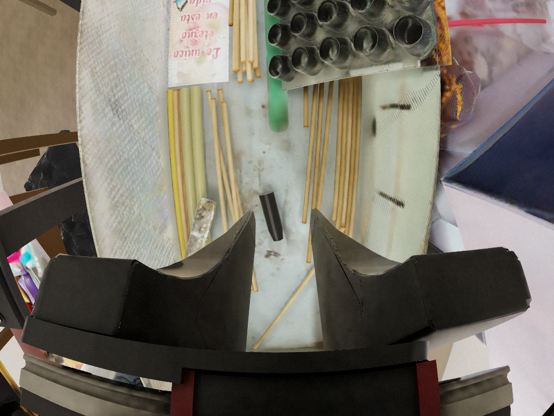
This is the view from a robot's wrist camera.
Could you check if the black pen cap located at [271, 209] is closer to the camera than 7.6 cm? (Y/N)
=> N
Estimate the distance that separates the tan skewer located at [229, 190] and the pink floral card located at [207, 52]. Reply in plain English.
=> distance from the tan skewer located at [229, 190] to the pink floral card located at [207, 52] is roughly 9.6 cm
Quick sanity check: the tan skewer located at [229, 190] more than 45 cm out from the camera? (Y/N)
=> N
